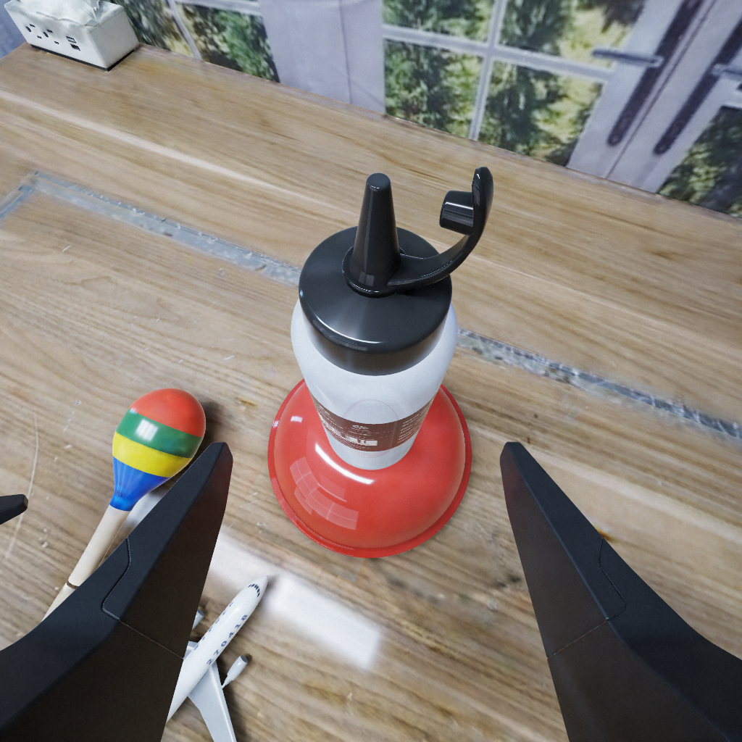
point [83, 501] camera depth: 29.8 centimeters.
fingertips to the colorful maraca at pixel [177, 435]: 20.2 centimeters.
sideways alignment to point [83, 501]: Left by 22.2 centimeters.
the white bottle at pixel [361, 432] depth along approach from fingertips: 2.8 centimeters.
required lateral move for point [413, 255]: Right.
